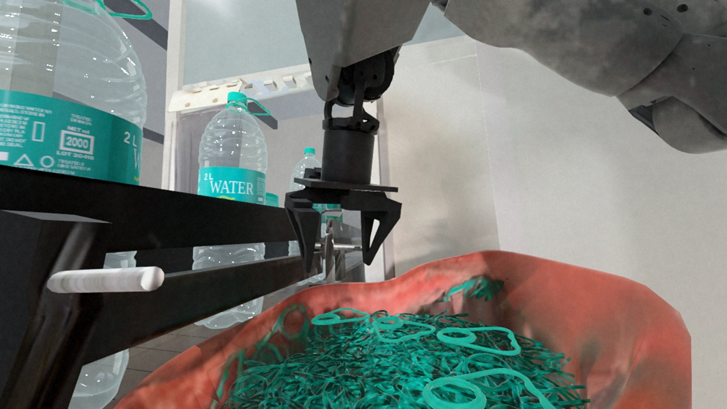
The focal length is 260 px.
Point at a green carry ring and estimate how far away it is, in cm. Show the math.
Location: (331, 321)
Opposite edges: (311, 319), (364, 312)
Span in the image = √((364 − 311)² + (319 − 312)²) = 53 px
Physical span ≈ 6.2 cm
Depth = focal length × physical span / span in the image = 260 × 6.2 / 53 = 30.4 cm
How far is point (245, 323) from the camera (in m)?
0.325
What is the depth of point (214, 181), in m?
0.360
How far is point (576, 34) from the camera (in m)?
0.333
